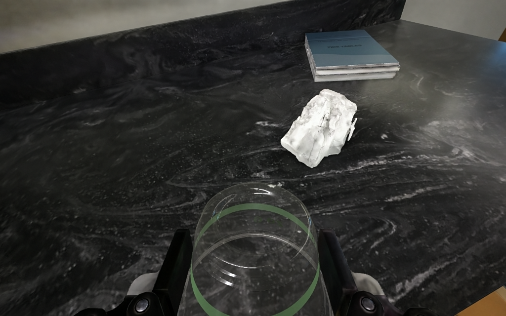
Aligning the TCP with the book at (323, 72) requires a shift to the right.
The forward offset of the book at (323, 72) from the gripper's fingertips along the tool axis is 35.3 centimetres.
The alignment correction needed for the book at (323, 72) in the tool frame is 13.6 centimetres right and 4.9 centimetres up.
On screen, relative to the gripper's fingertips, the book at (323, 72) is higher.
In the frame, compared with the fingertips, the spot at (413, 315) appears lower.
